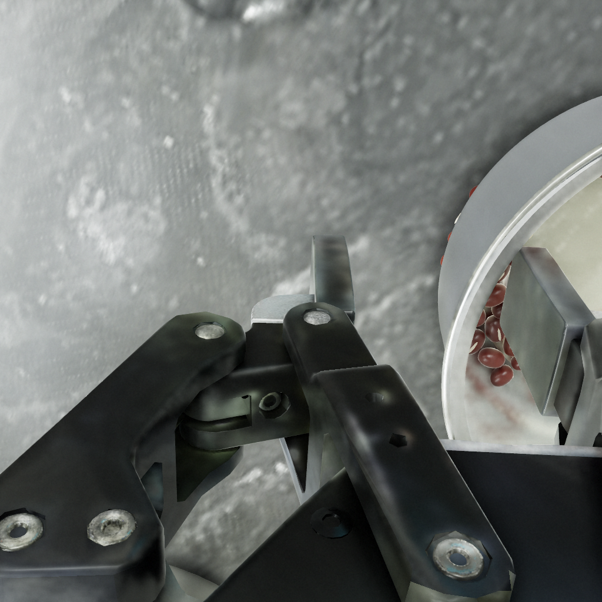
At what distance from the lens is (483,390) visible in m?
0.22

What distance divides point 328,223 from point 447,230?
0.03m

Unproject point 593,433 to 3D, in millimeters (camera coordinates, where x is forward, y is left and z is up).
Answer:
(108, -44, -20)

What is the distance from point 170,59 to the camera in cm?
18.6

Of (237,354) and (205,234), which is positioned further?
(205,234)

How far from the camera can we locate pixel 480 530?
78 mm

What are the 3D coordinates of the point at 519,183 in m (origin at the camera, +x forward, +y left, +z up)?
(0.163, -0.050, 0.027)

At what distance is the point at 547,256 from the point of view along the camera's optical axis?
16.1 centimetres

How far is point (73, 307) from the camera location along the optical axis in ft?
0.73

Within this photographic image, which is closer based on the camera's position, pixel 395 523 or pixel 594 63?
pixel 395 523

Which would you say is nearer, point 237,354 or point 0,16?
point 237,354

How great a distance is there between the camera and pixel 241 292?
0.715 ft

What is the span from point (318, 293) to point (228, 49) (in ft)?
0.27

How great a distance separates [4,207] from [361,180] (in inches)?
4.02

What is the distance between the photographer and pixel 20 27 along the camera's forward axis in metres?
0.18

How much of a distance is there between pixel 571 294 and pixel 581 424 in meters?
0.04

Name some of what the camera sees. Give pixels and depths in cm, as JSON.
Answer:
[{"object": "red bean", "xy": [488, 358], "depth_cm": 21.7}]

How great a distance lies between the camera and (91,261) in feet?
0.70
